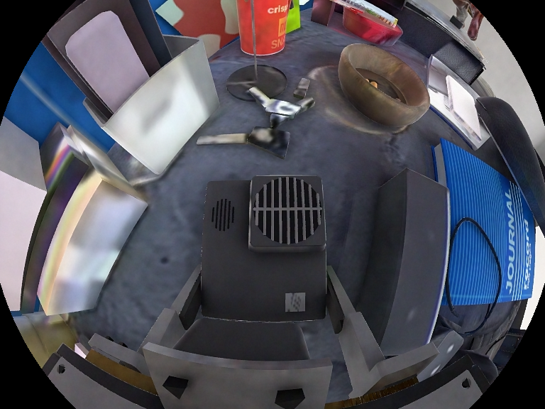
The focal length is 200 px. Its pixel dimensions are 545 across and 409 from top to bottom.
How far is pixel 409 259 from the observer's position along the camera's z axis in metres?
0.096

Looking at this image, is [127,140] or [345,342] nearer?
[345,342]

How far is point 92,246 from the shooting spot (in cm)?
10.1

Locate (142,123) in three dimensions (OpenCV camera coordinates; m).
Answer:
(-0.090, -0.056, 0.106)

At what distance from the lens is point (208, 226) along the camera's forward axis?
112mm

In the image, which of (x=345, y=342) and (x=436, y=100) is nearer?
(x=345, y=342)

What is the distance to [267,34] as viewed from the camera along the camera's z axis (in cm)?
17.3

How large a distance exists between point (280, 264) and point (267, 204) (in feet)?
0.113

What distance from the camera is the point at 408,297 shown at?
0.293ft

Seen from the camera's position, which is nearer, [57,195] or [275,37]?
[57,195]

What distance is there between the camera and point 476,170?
0.140m

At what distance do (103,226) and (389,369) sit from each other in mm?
181

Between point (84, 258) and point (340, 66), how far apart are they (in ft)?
0.946

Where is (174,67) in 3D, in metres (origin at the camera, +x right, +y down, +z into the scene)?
(-0.067, -0.095, 0.100)

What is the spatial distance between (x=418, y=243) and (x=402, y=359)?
8.2cm

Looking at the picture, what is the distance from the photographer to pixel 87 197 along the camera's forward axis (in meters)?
0.086

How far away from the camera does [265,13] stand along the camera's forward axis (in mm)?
143

